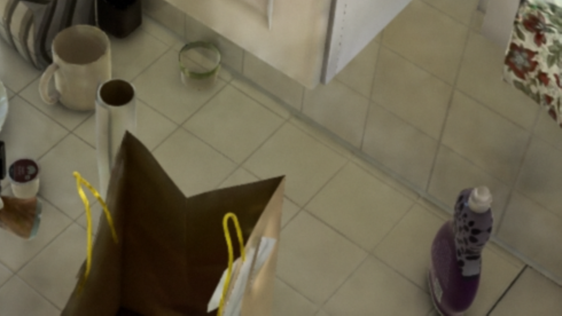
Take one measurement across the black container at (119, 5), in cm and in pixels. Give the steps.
Physical span: about 7.0 cm
Edge pixels: (96, 8), (141, 8)
Span in the image = 141 - 96 = 45 px
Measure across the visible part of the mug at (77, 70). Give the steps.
Physical span: about 12.5 cm
Edge pixels: (66, 106), (92, 26)
Span in the image = sqrt((92 - 66)^2 + (106 - 26)^2) = 84 px
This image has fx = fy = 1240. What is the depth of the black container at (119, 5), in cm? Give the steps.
Depth = focal length * physical span / span in the image = 1240 * 7.0 / 45 = 192.9 cm
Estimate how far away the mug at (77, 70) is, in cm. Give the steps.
Depth = focal length * physical span / span in the image = 1240 * 12.5 / 84 = 184.5 cm
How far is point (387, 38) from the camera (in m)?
1.587
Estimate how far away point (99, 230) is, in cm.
126.6
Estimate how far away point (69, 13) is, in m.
1.822
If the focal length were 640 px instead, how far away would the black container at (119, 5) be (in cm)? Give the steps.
Depth = focal length * physical span / span in the image = 640 * 7.0 / 45 = 99.6 cm
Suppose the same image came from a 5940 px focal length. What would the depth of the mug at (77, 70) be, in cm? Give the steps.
Depth = focal length * physical span / span in the image = 5940 * 12.5 / 84 = 883.9 cm
